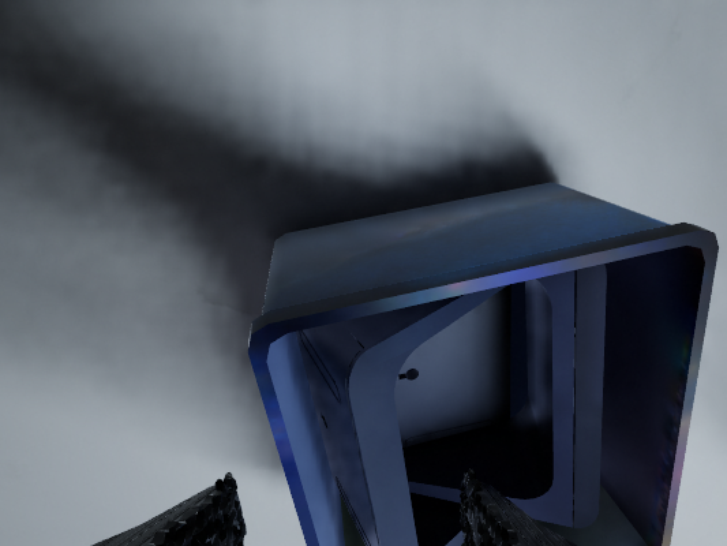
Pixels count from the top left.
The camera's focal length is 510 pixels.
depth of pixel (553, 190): 0.232 m
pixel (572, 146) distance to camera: 0.241 m
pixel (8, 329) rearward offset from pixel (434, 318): 0.043 m
